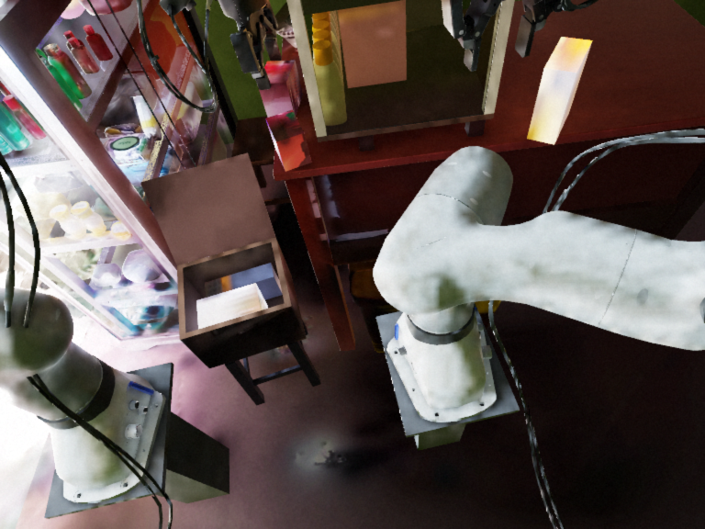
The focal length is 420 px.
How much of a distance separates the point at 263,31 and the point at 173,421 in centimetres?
78.1

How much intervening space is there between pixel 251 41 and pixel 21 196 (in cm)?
39.9

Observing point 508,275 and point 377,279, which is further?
point 377,279

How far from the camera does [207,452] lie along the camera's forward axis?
1.020 meters

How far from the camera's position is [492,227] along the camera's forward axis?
458 millimetres

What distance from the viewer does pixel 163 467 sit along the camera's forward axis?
2.393 ft

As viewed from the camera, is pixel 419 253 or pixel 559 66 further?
pixel 559 66

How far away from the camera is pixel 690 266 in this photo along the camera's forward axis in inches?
14.88

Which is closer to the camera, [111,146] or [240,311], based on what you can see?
[240,311]

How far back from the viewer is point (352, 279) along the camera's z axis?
1.010 meters

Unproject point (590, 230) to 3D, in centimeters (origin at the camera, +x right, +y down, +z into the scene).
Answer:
(24.2, -3.4, 42.6)

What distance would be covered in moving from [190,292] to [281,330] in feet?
0.848

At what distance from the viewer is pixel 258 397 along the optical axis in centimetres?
120.7

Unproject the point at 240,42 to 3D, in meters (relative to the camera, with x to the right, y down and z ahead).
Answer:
(-0.172, -0.340, 0.643)

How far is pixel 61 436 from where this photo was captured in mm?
673

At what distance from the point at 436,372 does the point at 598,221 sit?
35.2 cm

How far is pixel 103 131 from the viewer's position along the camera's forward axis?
115.3cm
